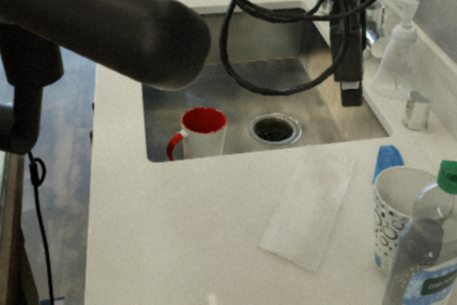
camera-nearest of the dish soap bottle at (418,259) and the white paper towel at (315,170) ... The dish soap bottle
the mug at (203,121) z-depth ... 1087 mm
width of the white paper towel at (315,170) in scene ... 83 mm
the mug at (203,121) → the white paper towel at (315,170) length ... 325 mm
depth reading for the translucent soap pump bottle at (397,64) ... 959 mm
